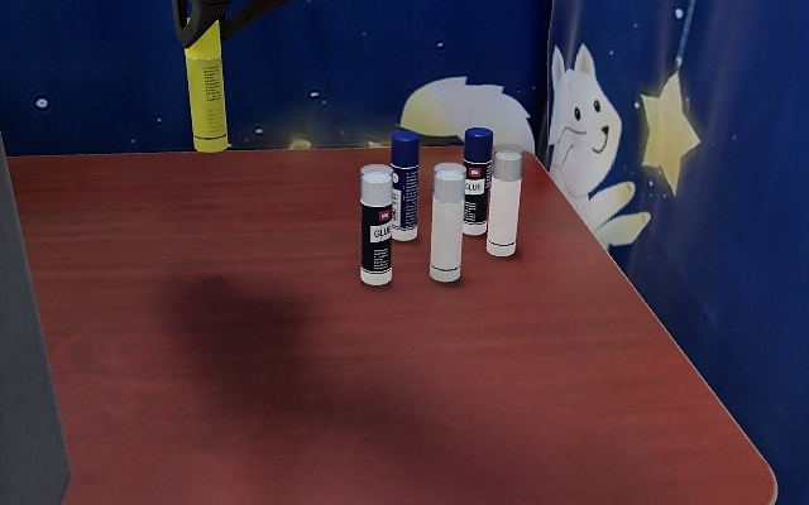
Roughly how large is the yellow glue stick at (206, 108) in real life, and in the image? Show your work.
Actual size ≈ 6.9 cm
Opposite edges: (203, 59), (210, 152)
Size in pixels = √((210 - 203)² + (152 - 59)²) = 93 px
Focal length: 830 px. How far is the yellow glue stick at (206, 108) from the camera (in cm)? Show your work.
Distance from the camera = focal length · actual size / size in pixels = 830 · 6.9 / 93 = 61.6 cm
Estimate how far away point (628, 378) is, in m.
0.560
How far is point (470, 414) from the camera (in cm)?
52.1
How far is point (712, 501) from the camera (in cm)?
45.7
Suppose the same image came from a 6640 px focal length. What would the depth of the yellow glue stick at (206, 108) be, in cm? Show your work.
Distance from the camera = focal length · actual size / size in pixels = 6640 · 6.9 / 93 = 492.6 cm
